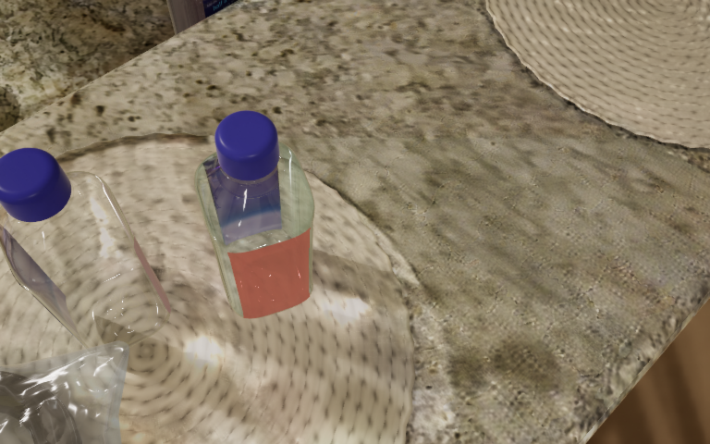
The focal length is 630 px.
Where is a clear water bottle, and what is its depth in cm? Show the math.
Location: (268, 238)
Edge pixels: (211, 242), (314, 212)
Apparent size = sqrt((314 - 211)^2 + (242 - 212)^2) = 107 px
Physical size: about 5.8 cm
Depth = focal length * physical size / apparent size = 630 * 5.8 / 107 = 34.1 cm
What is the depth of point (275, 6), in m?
0.603
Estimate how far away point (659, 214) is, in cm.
51.9
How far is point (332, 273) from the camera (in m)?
0.470
